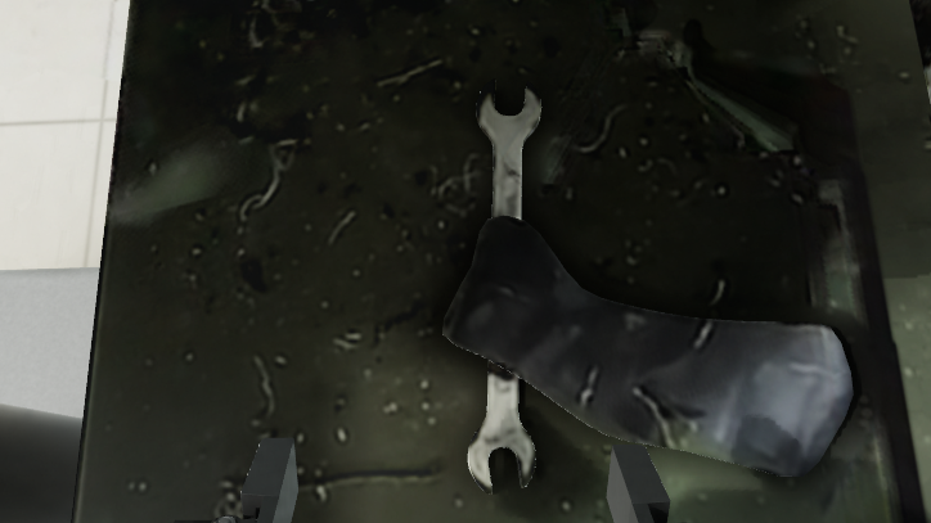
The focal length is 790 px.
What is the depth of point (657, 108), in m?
0.298
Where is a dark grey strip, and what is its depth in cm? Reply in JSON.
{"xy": [702, 366], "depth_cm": 26.6}
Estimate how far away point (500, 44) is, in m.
0.310
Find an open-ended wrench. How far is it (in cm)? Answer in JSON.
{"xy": [515, 130], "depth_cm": 29.5}
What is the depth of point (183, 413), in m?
0.280
